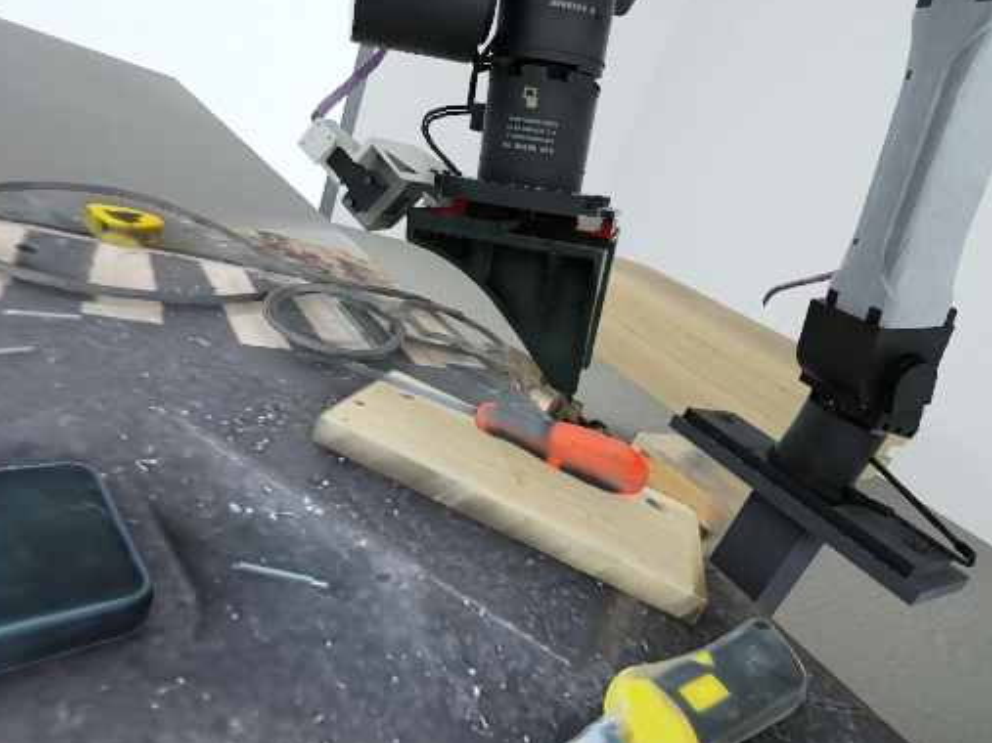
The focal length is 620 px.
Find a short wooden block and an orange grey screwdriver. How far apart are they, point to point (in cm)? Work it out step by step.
Short wooden block: pixel (601, 523), depth ≈ 33.6 cm
Orange grey screwdriver: pixel (595, 454), depth ≈ 35.8 cm
Offset in the image plane ≈ 3.6 cm
Depth offset = 35.8 - 33.6 = 2.2 cm
Total distance = √(offset in the image plane² + depth offset²) = √(3.6² + 2.2²) = 4.2 cm
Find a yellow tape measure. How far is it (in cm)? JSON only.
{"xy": [100, 218], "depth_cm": 49.1}
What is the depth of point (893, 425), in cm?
44.2
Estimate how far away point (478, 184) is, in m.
0.31
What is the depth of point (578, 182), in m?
0.32
